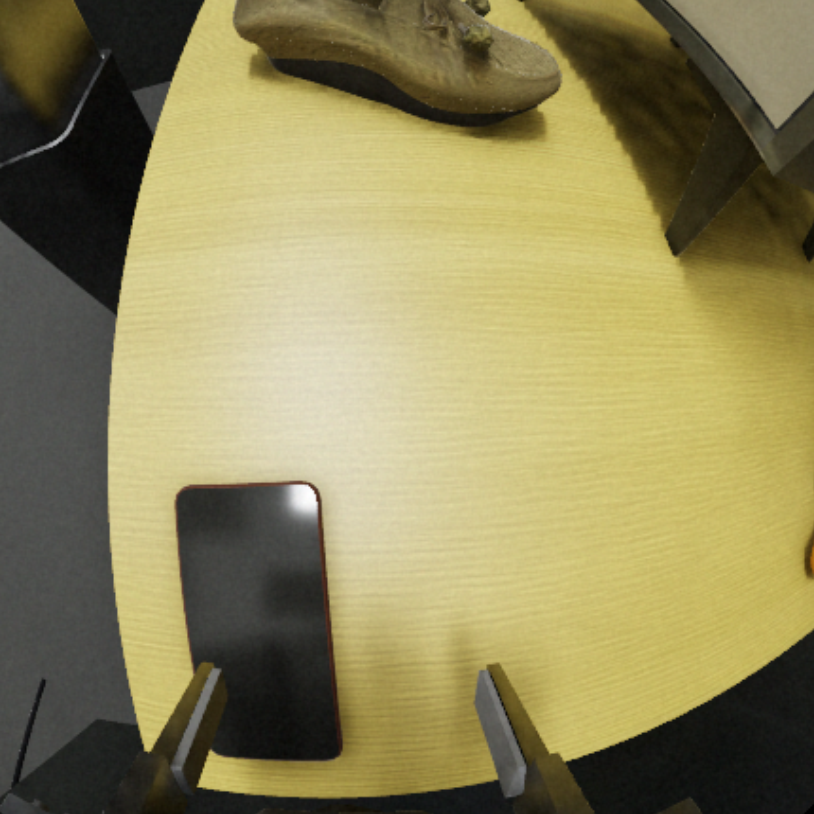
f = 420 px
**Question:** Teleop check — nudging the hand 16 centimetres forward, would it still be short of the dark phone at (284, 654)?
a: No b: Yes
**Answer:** a: No

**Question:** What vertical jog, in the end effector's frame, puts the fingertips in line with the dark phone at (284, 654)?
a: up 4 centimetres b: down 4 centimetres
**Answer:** b: down 4 centimetres

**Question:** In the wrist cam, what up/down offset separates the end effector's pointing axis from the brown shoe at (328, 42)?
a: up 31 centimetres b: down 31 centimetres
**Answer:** a: up 31 centimetres

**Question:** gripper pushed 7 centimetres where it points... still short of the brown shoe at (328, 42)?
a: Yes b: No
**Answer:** a: Yes

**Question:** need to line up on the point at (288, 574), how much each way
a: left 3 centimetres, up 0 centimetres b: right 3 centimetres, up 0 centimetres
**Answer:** a: left 3 centimetres, up 0 centimetres

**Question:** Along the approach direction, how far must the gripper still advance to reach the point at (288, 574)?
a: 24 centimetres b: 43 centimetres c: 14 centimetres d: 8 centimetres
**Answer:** d: 8 centimetres

